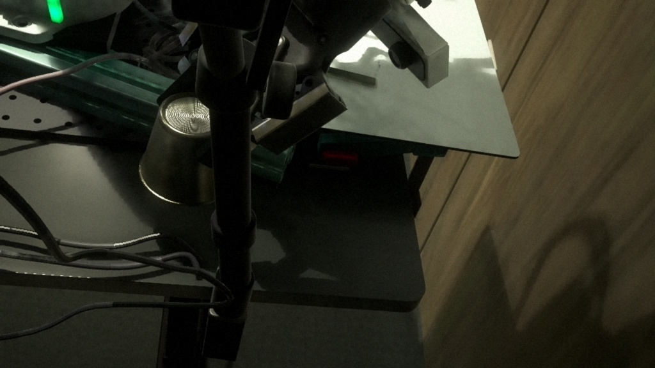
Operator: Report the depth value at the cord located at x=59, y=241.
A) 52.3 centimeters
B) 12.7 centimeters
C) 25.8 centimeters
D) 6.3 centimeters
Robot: A) 52.3 centimeters
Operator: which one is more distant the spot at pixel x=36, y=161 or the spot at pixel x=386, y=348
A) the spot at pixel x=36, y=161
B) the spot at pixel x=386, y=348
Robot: B) the spot at pixel x=386, y=348
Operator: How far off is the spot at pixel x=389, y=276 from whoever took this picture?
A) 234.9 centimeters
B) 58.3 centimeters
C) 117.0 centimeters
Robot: B) 58.3 centimeters
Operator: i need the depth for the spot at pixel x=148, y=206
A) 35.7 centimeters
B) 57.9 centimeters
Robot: B) 57.9 centimeters
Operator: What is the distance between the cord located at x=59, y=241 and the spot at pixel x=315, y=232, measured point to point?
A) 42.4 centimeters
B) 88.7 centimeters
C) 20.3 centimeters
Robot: C) 20.3 centimeters
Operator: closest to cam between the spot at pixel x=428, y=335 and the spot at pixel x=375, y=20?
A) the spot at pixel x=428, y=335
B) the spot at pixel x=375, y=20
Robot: B) the spot at pixel x=375, y=20
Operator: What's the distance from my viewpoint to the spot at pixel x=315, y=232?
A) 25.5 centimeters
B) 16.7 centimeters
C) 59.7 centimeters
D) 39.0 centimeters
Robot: C) 59.7 centimeters
